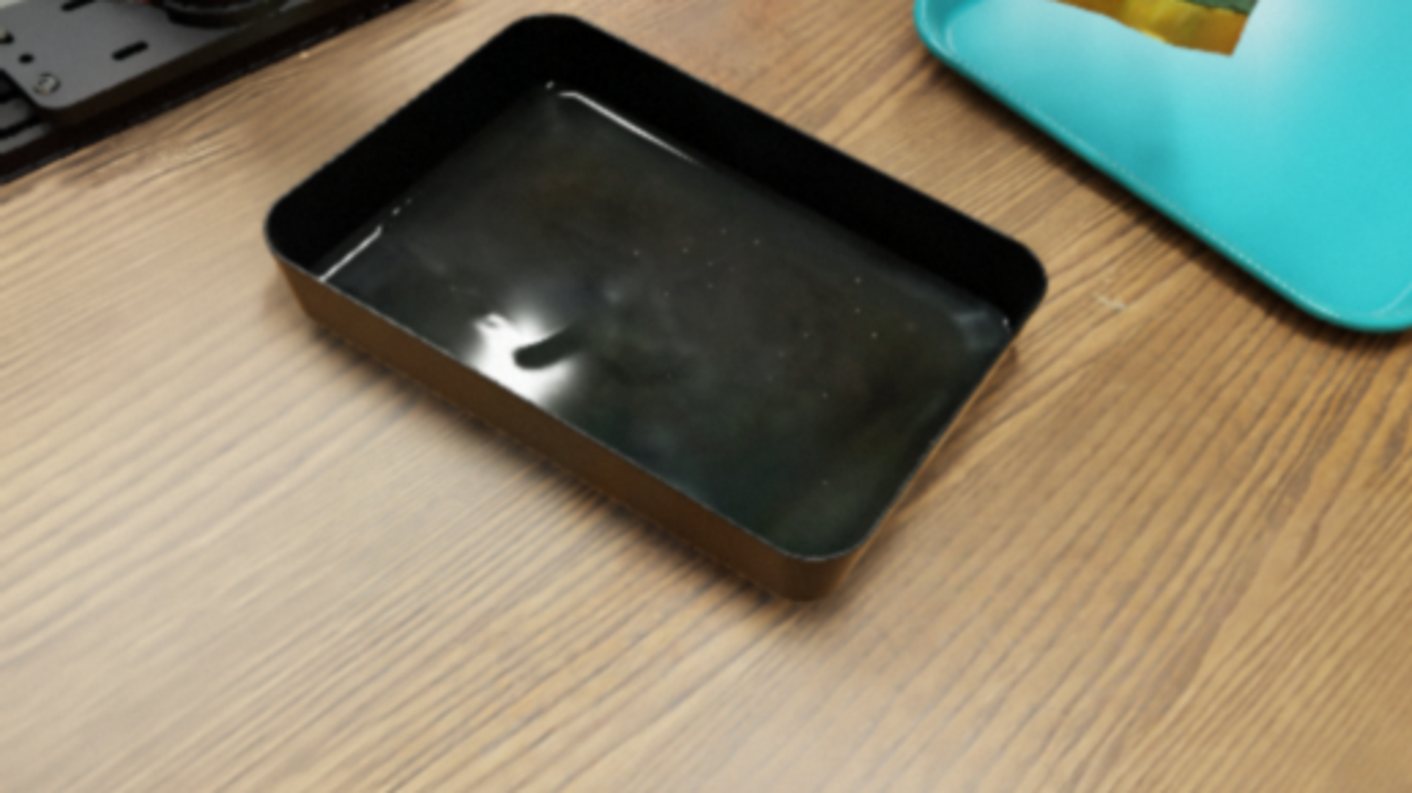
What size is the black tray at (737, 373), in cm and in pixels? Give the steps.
Physical span ≈ 26.7 cm
Edges: (389, 117), (941, 444)
Span in pixels = √((941 - 389)² + (444 - 117)²) = 642 px
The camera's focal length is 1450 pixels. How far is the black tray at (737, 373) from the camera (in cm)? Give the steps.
Depth = focal length × physical span / span in pixels = 1450 × 26.7 / 642 = 60.3 cm
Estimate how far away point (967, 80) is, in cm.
72.7
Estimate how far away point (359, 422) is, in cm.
55.5
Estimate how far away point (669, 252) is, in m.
0.618
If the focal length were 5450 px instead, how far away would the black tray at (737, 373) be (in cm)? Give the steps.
Depth = focal length × physical span / span in pixels = 5450 × 26.7 / 642 = 226.7 cm
